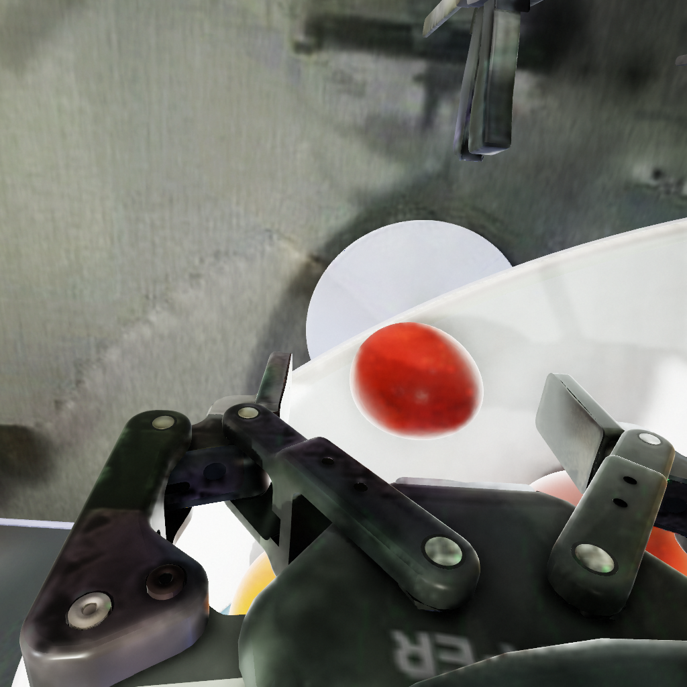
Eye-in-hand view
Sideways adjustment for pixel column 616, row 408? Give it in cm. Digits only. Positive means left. -9.4
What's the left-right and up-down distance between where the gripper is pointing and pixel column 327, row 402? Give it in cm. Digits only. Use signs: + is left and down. [+3.1, +2.6]
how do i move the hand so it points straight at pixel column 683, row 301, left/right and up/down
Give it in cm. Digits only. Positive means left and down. [-11.1, -1.8]
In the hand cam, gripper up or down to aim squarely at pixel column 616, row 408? down
